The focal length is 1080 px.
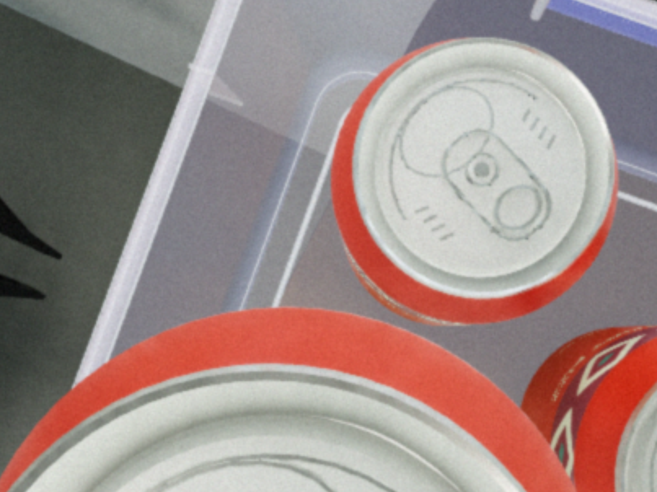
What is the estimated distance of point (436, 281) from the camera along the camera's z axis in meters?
0.223

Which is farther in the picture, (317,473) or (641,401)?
(641,401)

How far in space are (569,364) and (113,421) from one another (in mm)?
217

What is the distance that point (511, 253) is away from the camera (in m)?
0.227

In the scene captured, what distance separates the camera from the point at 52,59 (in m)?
1.116

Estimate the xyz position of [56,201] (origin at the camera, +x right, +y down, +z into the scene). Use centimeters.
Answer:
(-27.5, -4.5, 110.4)

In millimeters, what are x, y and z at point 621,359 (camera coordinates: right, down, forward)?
(66, 25, 240)

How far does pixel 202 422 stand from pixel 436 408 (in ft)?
0.068

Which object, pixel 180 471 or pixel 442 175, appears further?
pixel 442 175

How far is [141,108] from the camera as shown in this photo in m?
1.109

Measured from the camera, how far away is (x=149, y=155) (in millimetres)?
1105

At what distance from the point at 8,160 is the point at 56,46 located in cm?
12.6

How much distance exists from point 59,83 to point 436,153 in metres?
0.944

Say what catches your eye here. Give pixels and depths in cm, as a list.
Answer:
- red can [445, 204]: 22.8 cm

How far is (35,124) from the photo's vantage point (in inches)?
43.75

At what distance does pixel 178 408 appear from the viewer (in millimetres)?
93

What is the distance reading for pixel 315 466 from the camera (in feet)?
0.305

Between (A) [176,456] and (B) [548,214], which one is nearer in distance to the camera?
(A) [176,456]
